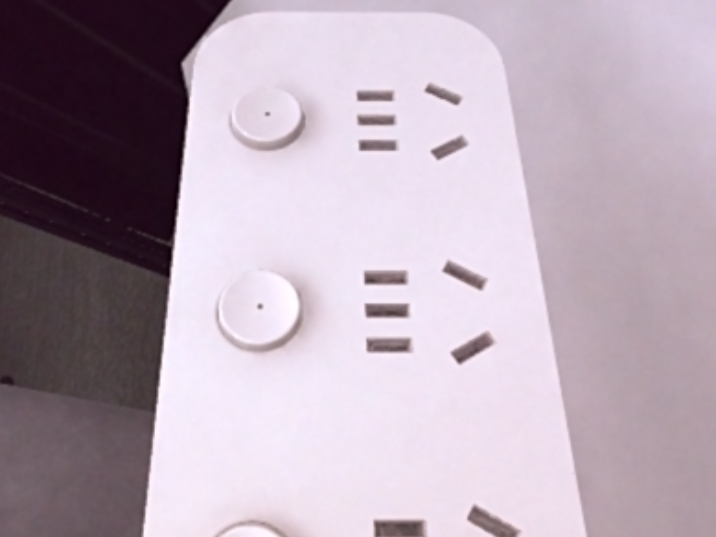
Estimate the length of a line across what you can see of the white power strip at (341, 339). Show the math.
True size ≈ 6.6 cm
Endpoints: (164, 339), (551, 339)
Apparent size = 551 − 164 = 387 px
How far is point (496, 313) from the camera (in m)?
0.10
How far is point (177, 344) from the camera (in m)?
0.10
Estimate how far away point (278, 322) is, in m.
0.10
